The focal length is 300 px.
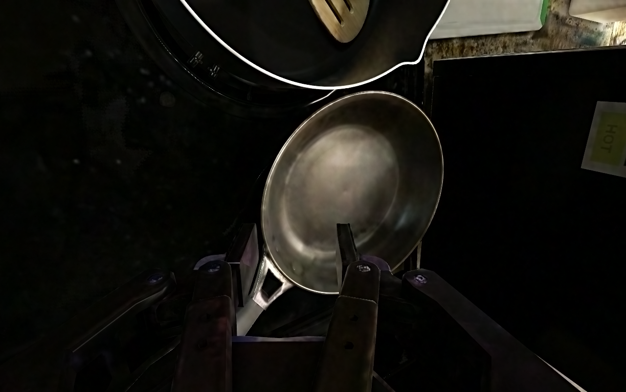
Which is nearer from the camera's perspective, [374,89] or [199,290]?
[199,290]

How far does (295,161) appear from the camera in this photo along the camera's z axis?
11.44 inches

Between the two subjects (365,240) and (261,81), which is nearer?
(261,81)

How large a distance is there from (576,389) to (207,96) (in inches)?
10.59

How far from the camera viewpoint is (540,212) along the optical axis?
31.1 centimetres

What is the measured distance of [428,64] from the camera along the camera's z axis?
41.3 cm

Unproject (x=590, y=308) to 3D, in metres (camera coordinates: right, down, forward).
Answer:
(0.270, 0.110, 0.292)

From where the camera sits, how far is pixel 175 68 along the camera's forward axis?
0.774 feet

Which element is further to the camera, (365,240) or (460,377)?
(365,240)

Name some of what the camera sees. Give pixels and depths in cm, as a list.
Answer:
- wooden slotted spatula [353,17]: 26.1 cm

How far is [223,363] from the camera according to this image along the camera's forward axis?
66mm

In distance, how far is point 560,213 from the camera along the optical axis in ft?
0.967

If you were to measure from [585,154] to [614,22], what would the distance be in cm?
54.8

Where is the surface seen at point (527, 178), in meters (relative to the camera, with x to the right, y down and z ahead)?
(0.225, -0.018, 0.315)

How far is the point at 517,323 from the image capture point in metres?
0.367

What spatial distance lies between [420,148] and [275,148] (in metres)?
0.160

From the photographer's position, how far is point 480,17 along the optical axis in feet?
1.365

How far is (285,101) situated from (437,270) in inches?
13.59
